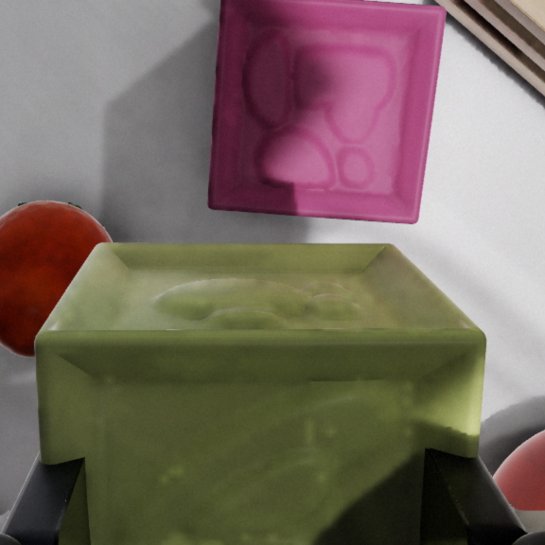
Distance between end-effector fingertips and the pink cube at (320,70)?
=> approx. 0.115 meters
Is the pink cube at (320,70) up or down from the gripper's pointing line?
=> up
